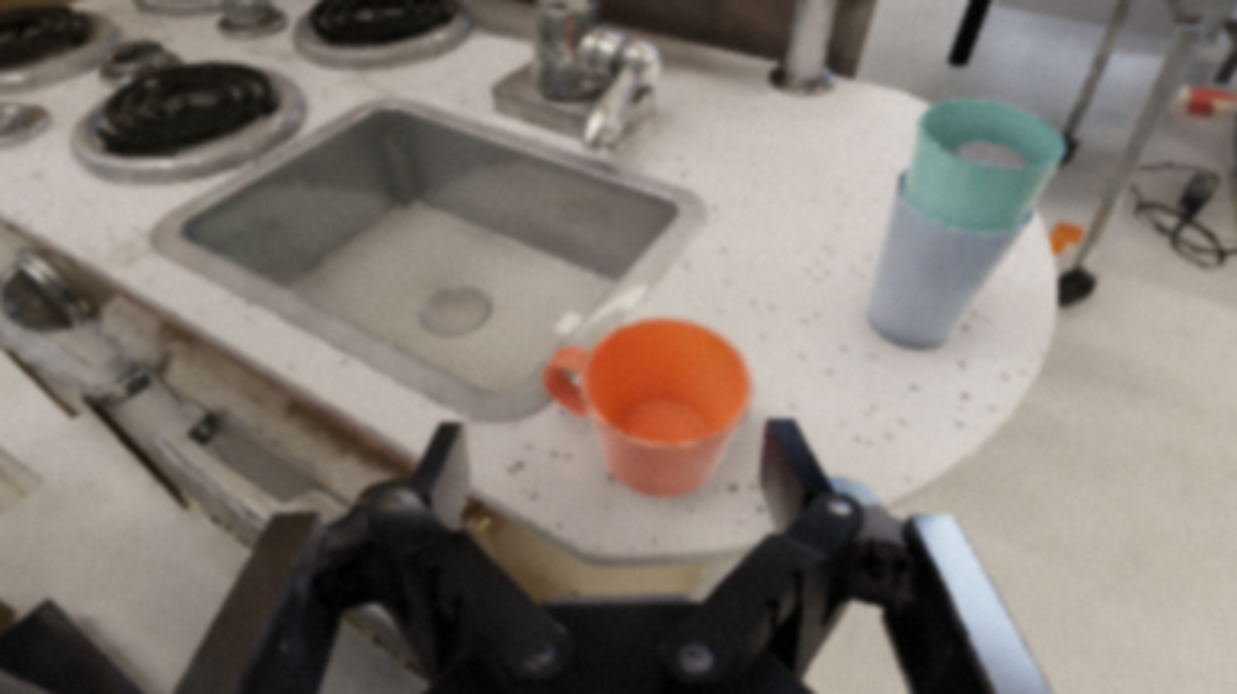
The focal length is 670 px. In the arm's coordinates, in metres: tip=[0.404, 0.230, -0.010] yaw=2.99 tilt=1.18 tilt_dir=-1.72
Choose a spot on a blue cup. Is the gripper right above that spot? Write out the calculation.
Blue cup: at (906, 295)
Where the gripper would land: (616, 504)
Error right in the picture ≈ 0.117 m
Error up in the picture ≈ 0.077 m
Picture right, in the arm's axes = (cos(yaw), sin(yaw)) = (cos(2.99), sin(2.99)) = (-0.989, 0.151)
Picture up, in the arm's axes = (-sin(yaw), cos(yaw)) = (-0.151, -0.989)
Move = error right × picture right + error up × picture up = 0.117 × (-0.989, 0.151) + 0.077 × (-0.151, -0.989) = (-0.127, -0.058) m
New position = tip + move = (0.404, 0.230) + (-0.127, -0.058) = (0.277, 0.172) m
Distance to move = √((-0.127)² + (-0.058)²) = 0.140 m
Lined up (within 0.02 m)? 0.140 ≥ 0.02, so no
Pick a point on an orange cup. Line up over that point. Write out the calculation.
Orange cup: at (663, 391)
Where the gripper would land: (616, 504)
Error right in the picture ≈ 0.018 m
Error up in the picture ≈ 0.045 m
Picture right, in the arm's axes = (cos(yaw), sin(yaw)) = (cos(2.99), sin(2.99)) = (-0.989, 0.151)
Picture up, in the arm's axes = (-sin(yaw), cos(yaw)) = (-0.151, -0.989)
Move = error right × picture right + error up × picture up = 0.018 × (-0.989, 0.151) + 0.045 × (-0.151, -0.989) = (-0.025, -0.042) m
New position = tip + move = (0.404, 0.230) + (-0.025, -0.042) = (0.379, 0.188) m
Distance to move = √((-0.025)² + (-0.042)²) = 0.049 m
Lined up before moving (within 0.02 m)? 0.049 ≥ 0.02, so no
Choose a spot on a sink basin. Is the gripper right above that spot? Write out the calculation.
Sink basin: at (356, 228)
Where the gripper would land: (616, 504)
Error right in the picture ≈ -0.175 m
Error up in the picture ≈ 0.245 m
Picture right, in the arm's axes = (cos(yaw), sin(yaw)) = (cos(2.99), sin(2.99)) = (-0.989, 0.151)
Picture up, in the arm's axes = (-sin(yaw), cos(yaw)) = (-0.151, -0.989)
Move = error right × picture right + error up × picture up = -0.175 × (-0.989, 0.151) + 0.245 × (-0.151, -0.989) = (0.136, -0.269) m
New position = tip + move = (0.404, 0.230) + (0.136, -0.269) = (0.540, -0.039) m
Distance to move = √(0.136² + (-0.269)²) = 0.301 m
Lined up (within 0.02 m)? 0.301 ≥ 0.02, so no
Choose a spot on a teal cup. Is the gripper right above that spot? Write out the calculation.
Teal cup: at (992, 187)
Where the gripper would land: (616, 504)
Error right in the picture ≈ 0.125 m
Error up in the picture ≈ 0.069 m
Picture right, in the arm's axes = (cos(yaw), sin(yaw)) = (cos(2.99), sin(2.99)) = (-0.989, 0.151)
Picture up, in the arm's axes = (-sin(yaw), cos(yaw)) = (-0.151, -0.989)
Move = error right × picture right + error up × picture up = 0.125 × (-0.989, 0.151) + 0.069 × (-0.151, -0.989) = (-0.134, -0.049) m
New position = tip + move = (0.404, 0.230) + (-0.134, -0.049) = (0.270, 0.181) m
Distance to move = √((-0.134)² + (-0.049)²) = 0.143 m
Lined up (within 0.02 m)? 0.143 ≥ 0.02, so no
